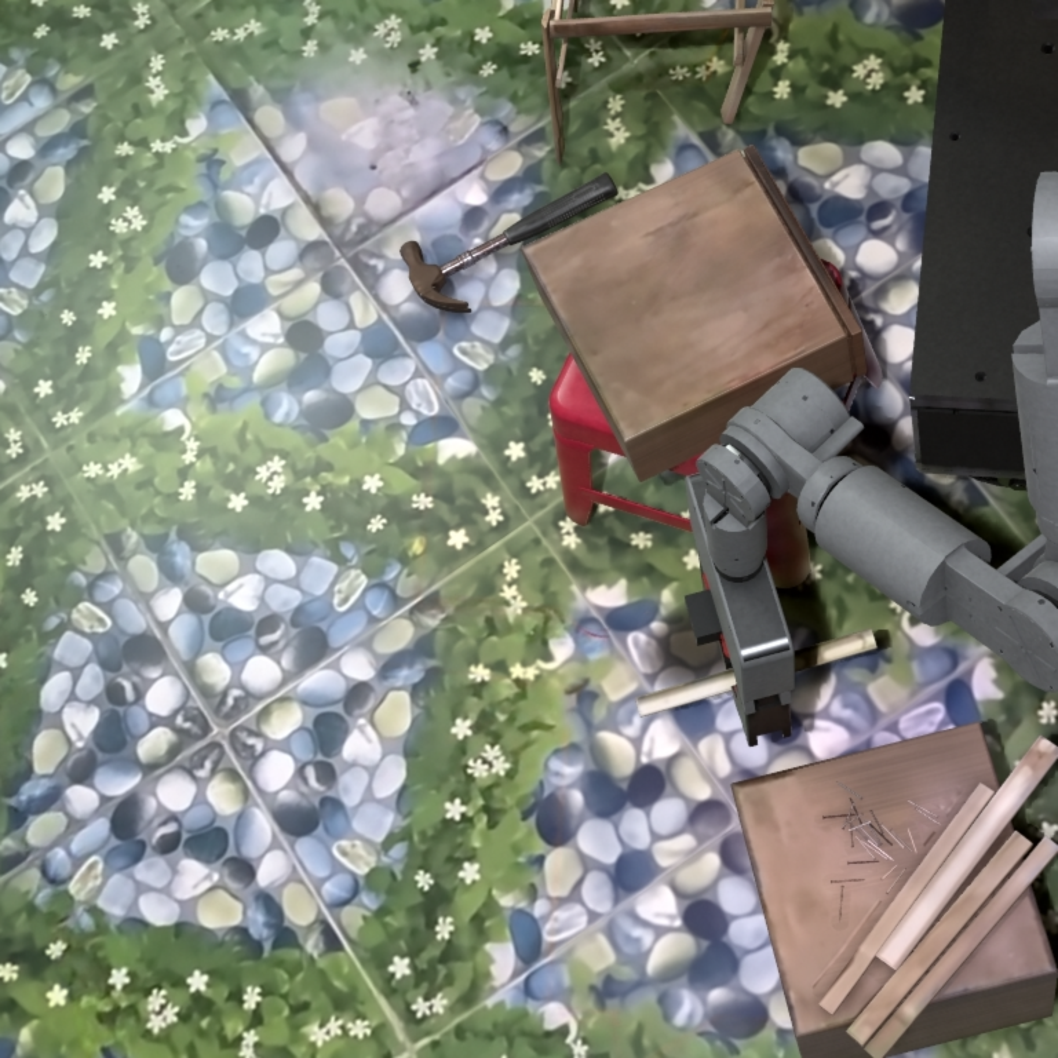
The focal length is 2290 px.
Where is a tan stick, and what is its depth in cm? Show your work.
Pixel: (896, 987)
Endpoints: (854, 1039), (1024, 837)
Size in pixels = sqrt((1024 - 854)**2 + (1039 - 837)**2) = 264 px
Physical size ~ 23.1 cm
Distance from the camera = focal length * physical size / size in pixels = 2290 * 23.1 / 264 = 200.4 cm
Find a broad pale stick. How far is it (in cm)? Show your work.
Pixel: (951, 875)
Endpoints: (884, 964), (1052, 742)
Size in pixels = sqrt((1052 - 884)**2 + (964 - 742)**2) = 278 px
Physical size ~ 24.7 cm
Distance from the camera = focal length * physical size / size in pixels = 2290 * 24.7 / 278 = 203.5 cm
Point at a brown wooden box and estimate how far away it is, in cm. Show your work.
Pixel: (696, 258)
Endpoints: (577, 366), (816, 252)
Size in pixels = sqrt((816 - 577)**2 + (366 - 252)**2) = 265 px
Physical size ~ 24.5 cm
Distance from the camera = focal length * physical size / size in pixels = 2290 * 24.5 / 265 = 211.7 cm
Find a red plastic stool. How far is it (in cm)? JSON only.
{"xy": [573, 431], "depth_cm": 224.8}
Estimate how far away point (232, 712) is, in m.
2.468
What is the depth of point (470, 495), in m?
2.504
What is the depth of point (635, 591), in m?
2.429
